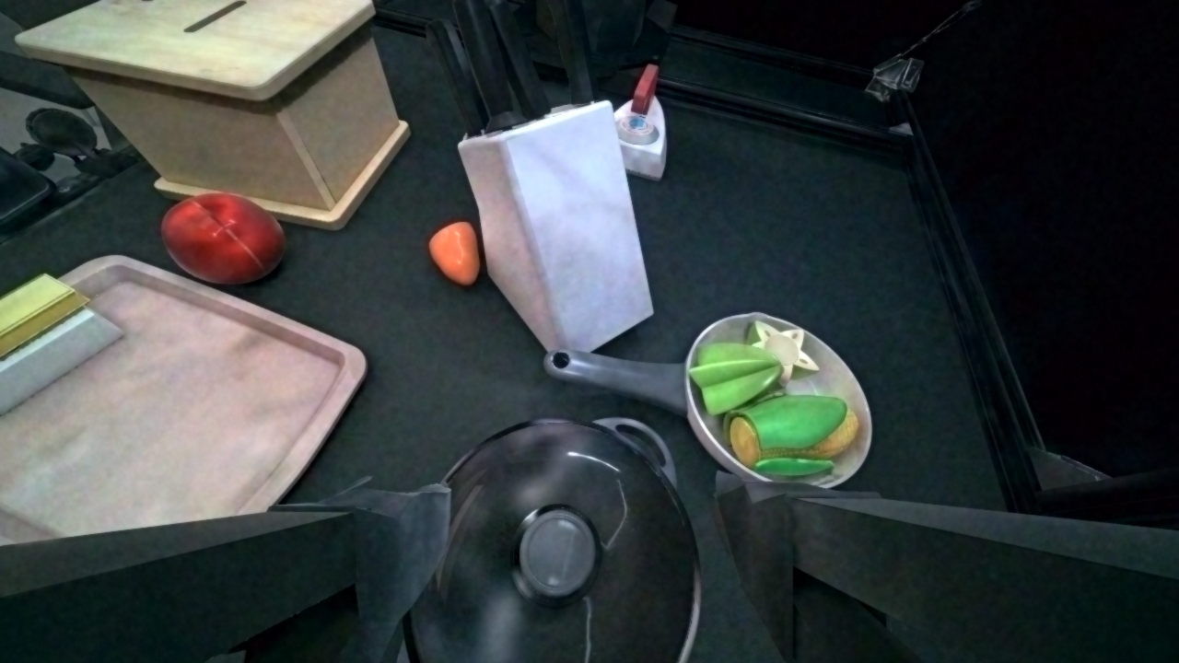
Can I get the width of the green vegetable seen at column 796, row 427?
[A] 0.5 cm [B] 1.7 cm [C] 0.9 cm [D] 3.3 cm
D
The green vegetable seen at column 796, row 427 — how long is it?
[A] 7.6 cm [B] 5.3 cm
B
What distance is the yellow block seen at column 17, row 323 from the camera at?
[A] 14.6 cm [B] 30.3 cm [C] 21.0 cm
C
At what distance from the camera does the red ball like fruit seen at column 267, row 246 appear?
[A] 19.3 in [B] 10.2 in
B
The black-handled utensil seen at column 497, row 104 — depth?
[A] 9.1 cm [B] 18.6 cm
B
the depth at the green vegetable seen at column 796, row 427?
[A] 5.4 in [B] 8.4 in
B
